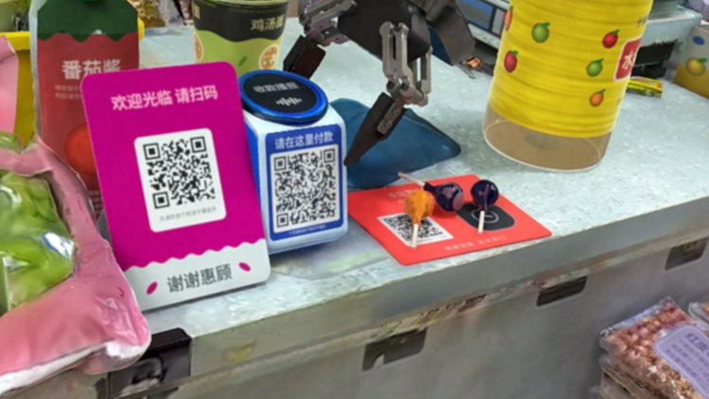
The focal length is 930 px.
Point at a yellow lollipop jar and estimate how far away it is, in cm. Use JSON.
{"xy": [564, 85], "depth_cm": 87.9}
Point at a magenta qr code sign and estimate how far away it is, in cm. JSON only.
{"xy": [184, 242], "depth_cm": 65.2}
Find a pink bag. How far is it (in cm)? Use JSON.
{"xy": [9, 362], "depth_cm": 54.4}
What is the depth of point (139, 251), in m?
0.634
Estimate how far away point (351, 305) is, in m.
0.702
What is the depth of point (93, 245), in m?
0.594
